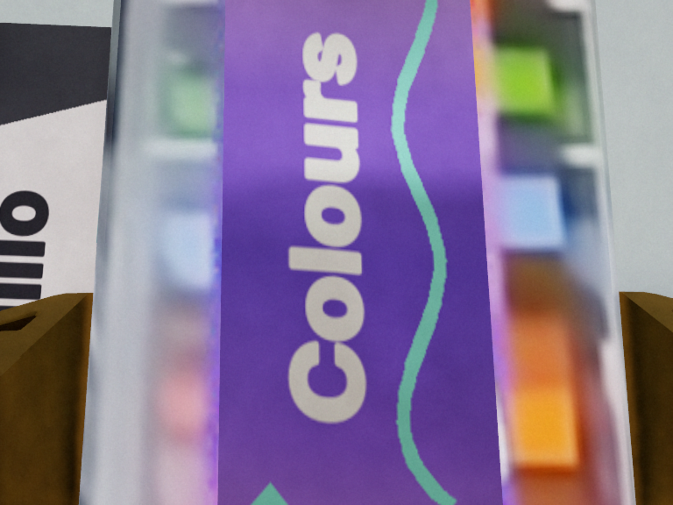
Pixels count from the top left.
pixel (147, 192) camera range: 8.0 cm
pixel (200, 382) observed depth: 7.6 cm
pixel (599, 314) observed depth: 7.7 cm
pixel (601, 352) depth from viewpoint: 7.7 cm
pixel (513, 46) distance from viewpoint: 8.4 cm
